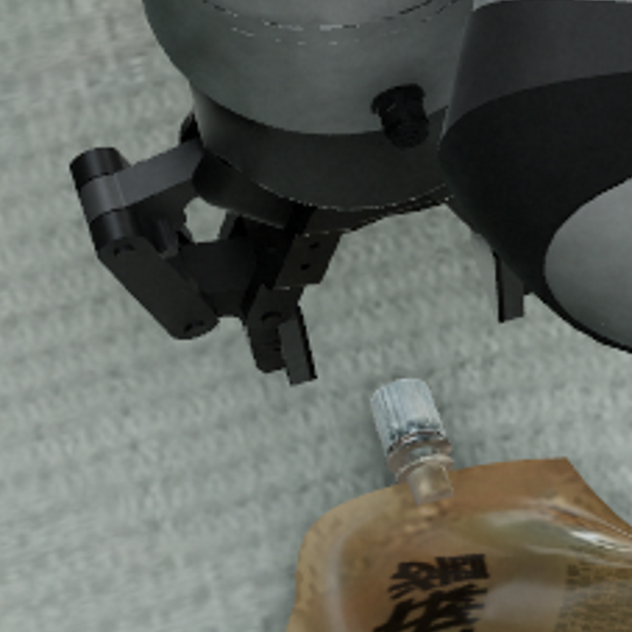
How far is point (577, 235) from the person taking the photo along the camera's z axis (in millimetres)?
968

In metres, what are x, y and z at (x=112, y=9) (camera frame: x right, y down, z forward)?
(-0.054, -0.081, 1.405)

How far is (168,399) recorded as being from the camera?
4.436 ft

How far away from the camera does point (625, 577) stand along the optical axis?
129.3 cm

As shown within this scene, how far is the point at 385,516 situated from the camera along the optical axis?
1.322m

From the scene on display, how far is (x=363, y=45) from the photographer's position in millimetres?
1081

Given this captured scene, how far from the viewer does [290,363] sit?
4.156 ft

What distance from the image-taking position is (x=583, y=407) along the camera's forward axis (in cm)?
134.2

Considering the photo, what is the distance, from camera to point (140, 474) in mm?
1343

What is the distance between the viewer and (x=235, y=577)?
1328 mm

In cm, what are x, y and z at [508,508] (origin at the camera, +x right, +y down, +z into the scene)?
(4.8, 4.8, 132.0)

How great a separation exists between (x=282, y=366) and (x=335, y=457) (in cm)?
7.1

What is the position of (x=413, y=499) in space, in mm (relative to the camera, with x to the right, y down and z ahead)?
(24, 46, 1324)
